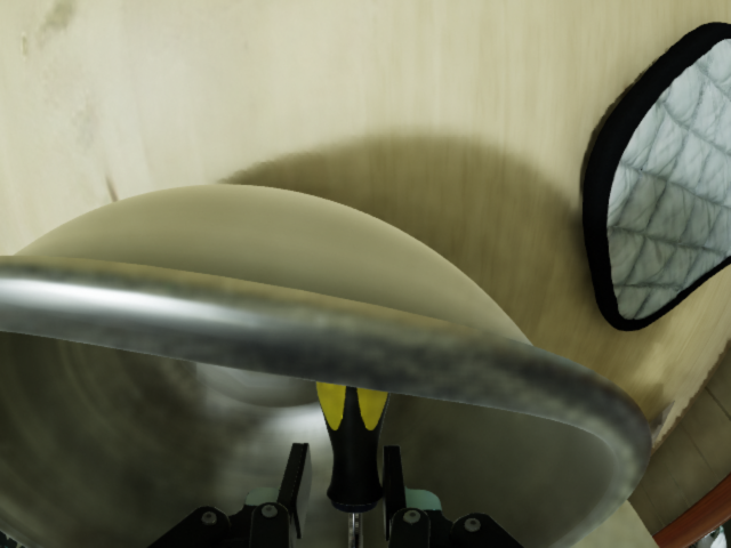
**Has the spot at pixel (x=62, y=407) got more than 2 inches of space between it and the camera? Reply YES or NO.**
YES.

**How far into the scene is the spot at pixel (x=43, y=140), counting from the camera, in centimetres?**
10.2 centimetres.

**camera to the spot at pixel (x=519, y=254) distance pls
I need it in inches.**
6.2 inches.

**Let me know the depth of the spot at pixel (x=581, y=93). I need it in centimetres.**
12.0 centimetres.

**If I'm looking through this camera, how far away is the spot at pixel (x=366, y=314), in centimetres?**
2.1 centimetres.

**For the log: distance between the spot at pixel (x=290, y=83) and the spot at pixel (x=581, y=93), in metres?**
0.118 metres.

